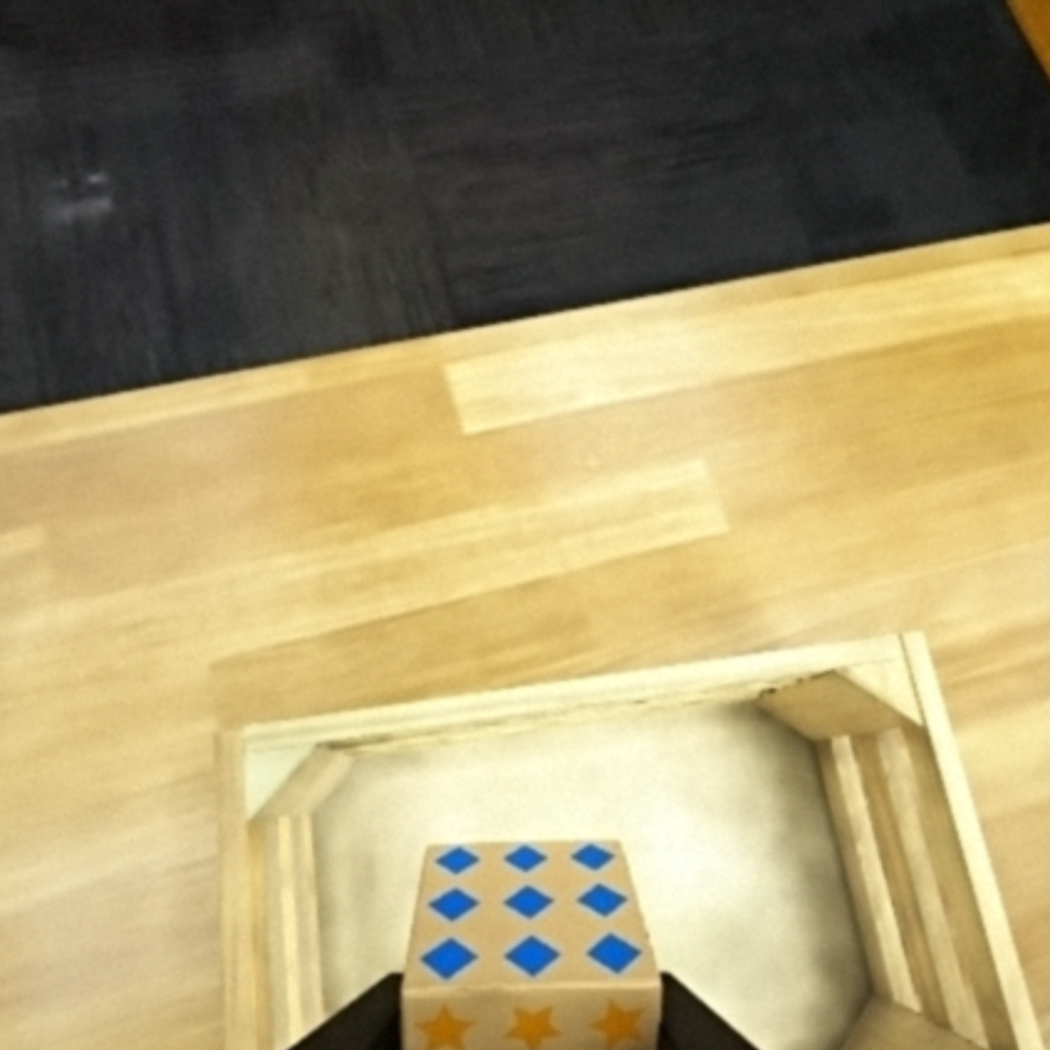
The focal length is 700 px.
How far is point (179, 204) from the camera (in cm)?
108.6
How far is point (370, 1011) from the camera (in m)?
0.08
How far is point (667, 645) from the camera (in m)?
0.22
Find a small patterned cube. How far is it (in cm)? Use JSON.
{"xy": [526, 1043], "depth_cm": 7.9}
